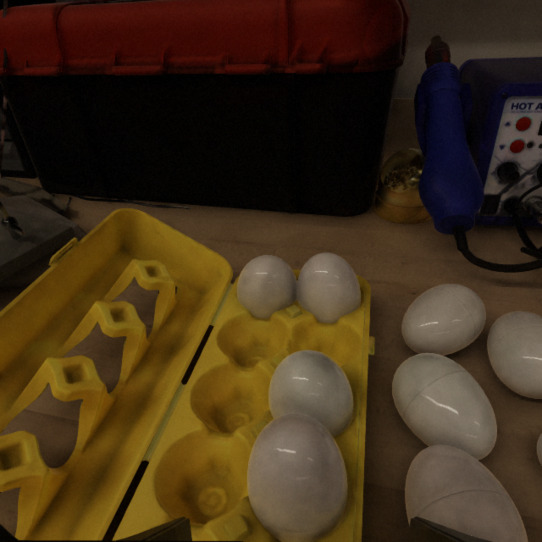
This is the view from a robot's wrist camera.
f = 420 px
Does the blue hot air gun at (448, 186) appear deeper in the image than the white egg at (291, 487)? Yes or no?
yes

For this image, determine the depth of point (272, 487). Measure in cm. A rough figure will do. Number only.
17

So how far away from us is point (119, 163) in this picture? Measure in cm. A rough figure will do. Number only.
51

Which has more distance from the camera: point (404, 296) or point (499, 427)?
point (404, 296)

How far is point (343, 485) from me, looking through this camera? Measure in cm. A rough figure will do. Number only.
18

At what distance from the camera does point (190, 193) appear? Measure in cm. A rough figure will do. Number only.
51

